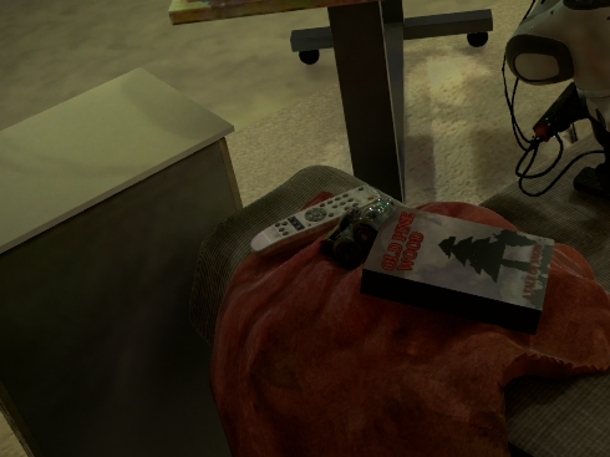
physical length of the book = 6.7 in
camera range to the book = 34.0 in
